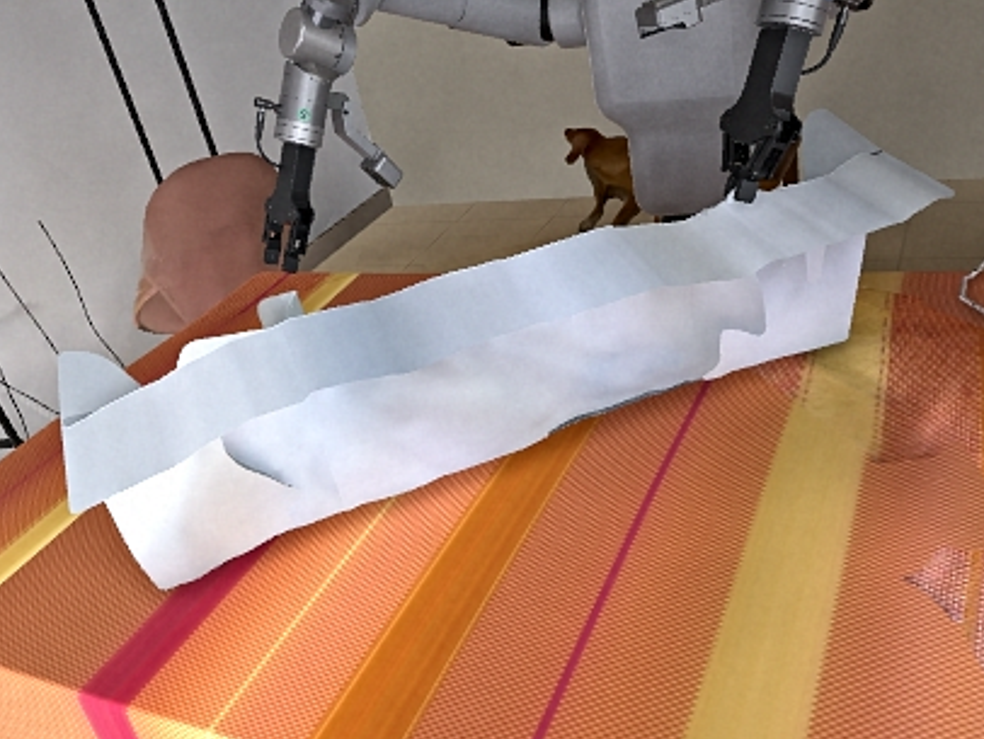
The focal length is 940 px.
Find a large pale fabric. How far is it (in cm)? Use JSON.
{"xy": [367, 425], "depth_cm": 88.3}
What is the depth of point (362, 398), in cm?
86.9
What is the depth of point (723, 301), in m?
0.93
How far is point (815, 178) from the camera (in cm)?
88.3
